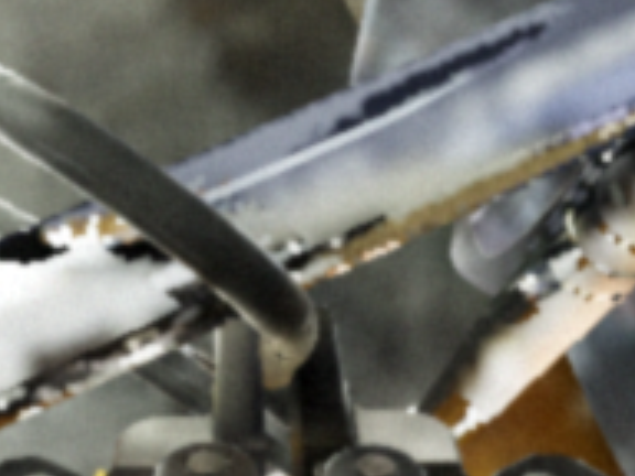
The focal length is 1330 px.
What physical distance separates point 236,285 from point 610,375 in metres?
0.284

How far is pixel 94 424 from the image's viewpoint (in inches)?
22.24

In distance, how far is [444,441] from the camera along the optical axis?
0.546 feet

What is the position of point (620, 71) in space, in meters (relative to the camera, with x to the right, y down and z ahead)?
(0.036, -0.020, 0.161)

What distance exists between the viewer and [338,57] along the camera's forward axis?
0.624m

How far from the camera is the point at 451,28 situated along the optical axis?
0.433m

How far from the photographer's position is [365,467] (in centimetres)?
15.2

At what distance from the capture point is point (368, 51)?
501 mm

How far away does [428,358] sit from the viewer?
0.583 metres

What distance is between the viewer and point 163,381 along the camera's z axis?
359 mm

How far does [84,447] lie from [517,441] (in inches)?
21.19

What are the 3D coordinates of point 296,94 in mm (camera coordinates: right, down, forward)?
(-10, -67, 617)
